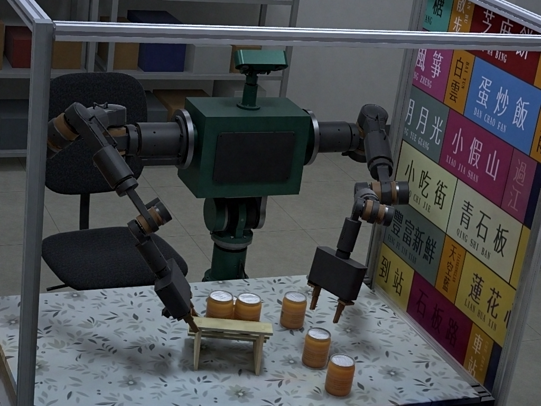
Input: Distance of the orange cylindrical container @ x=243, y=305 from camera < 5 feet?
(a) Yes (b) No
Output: (b)
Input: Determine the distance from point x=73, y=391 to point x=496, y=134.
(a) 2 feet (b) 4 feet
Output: (b)
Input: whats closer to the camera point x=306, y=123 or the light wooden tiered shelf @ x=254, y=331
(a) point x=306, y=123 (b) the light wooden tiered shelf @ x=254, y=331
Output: (b)
